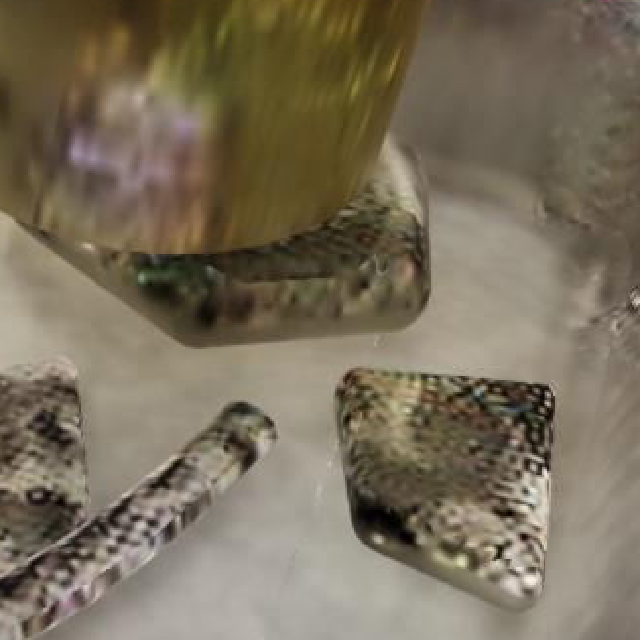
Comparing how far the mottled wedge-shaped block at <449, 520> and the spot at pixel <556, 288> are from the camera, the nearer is the mottled wedge-shaped block at <449, 520>.
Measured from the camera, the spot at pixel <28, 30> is 0.210 m away.
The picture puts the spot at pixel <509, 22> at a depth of 0.305 m.
